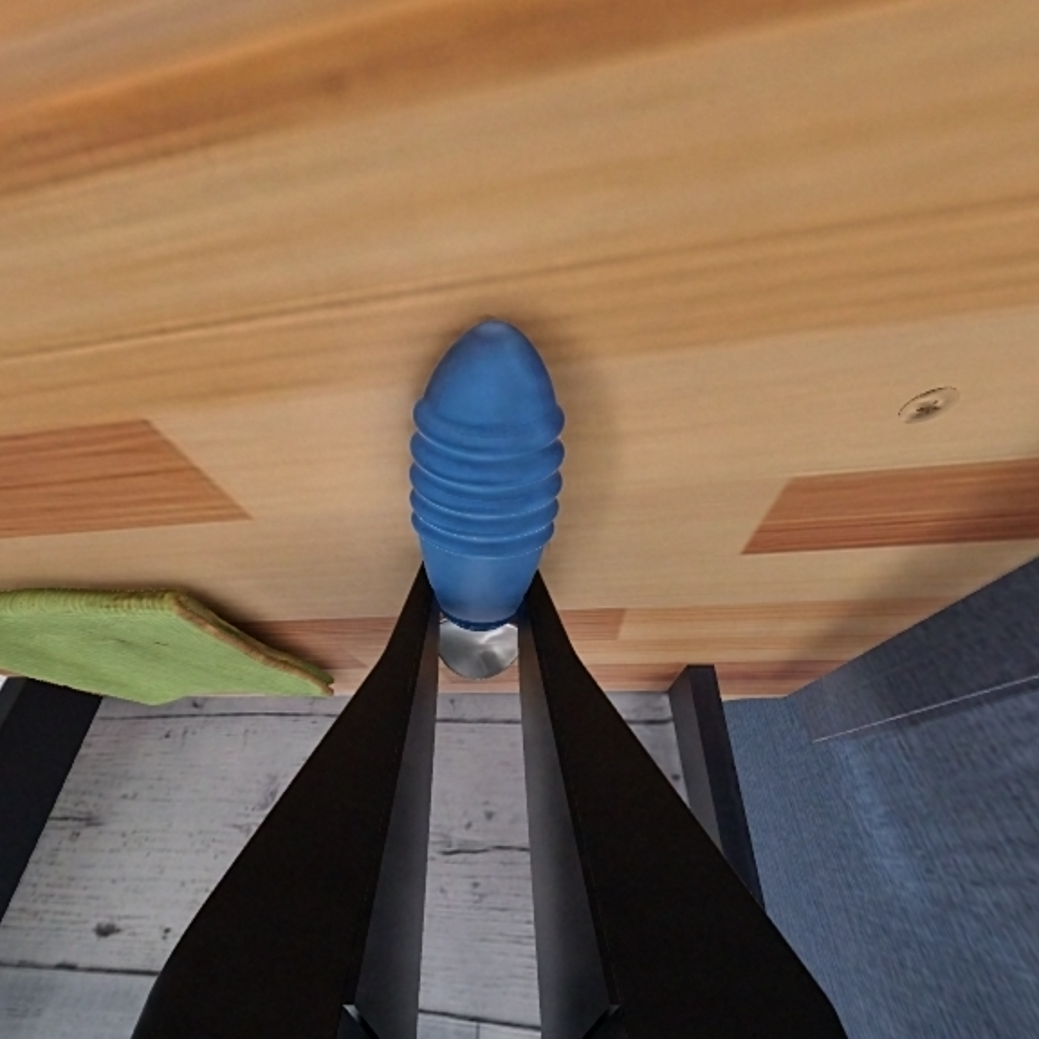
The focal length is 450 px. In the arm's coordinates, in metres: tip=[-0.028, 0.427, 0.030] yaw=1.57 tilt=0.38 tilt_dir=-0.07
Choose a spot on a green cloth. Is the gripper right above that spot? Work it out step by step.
Green cloth: pixel (53, 634)
Where the gripper would land: (482, 548)
Offset right in the image ≈ -0.139 m
Offset up in the image ≈ -0.049 m
Image right, in the arm's axes = (cos(yaw), sin(yaw)) = (cos(1.57), sin(1.57)) = (0.001, 1.000)
Image up, in the arm's axes = (-sin(yaw), cos(yaw)) = (-1.000, 0.001)
Move = offset right · image right + offset up · image up = -0.139 · (0.001, 1.000) + (-0.049) · (-1.000, 0.001) = (0.049, -0.139) m
Goal = tip + move = (-0.028, 0.427) + (0.049, -0.139) = (0.021, 0.288) m
Distance to move = √(0.049² + (-0.139)²) = 0.147 m
Lined up (within 0.02 m)? 0.147 ≥ 0.02, so no
